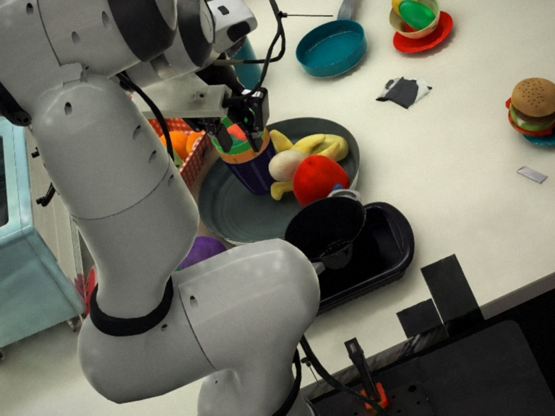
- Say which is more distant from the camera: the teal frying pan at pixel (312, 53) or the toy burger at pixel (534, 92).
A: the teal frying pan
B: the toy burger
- A
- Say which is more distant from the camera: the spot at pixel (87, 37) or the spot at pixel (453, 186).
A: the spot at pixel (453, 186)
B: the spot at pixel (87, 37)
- A
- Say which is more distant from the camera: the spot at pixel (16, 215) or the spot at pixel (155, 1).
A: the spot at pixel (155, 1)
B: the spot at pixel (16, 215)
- B
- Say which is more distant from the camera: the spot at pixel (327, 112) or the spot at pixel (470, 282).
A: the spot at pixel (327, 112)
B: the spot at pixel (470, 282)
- A
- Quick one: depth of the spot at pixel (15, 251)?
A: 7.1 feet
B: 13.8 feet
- A
